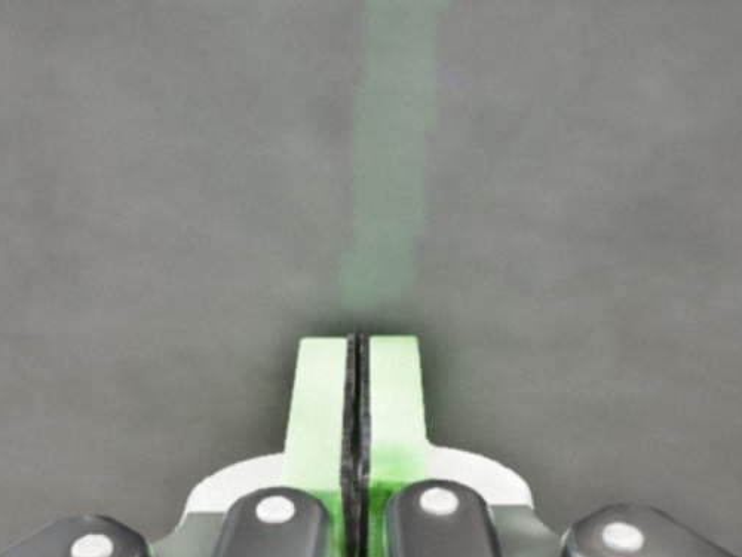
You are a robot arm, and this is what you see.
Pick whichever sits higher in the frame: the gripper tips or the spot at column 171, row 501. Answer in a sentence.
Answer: In the frame, the gripper tips appear higher than the spot at column 171, row 501.
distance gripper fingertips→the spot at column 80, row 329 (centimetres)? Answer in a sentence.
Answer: Distance from the claw tips to the spot at column 80, row 329 is estimated at 4.7 cm.
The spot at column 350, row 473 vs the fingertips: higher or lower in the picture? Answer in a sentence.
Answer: In the picture, the spot at column 350, row 473 appears lower than the fingertips.
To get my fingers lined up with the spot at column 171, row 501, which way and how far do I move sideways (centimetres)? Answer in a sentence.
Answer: Relative to the jaws, the side-to-side position of the spot at column 171, row 501 is 3.3 cm left.
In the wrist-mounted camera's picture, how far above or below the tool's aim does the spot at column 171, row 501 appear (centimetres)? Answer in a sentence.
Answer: To bring the jaws onto the spot at column 171, row 501 vertically in the wrist view, the gripper should travel 2.6 cm down.
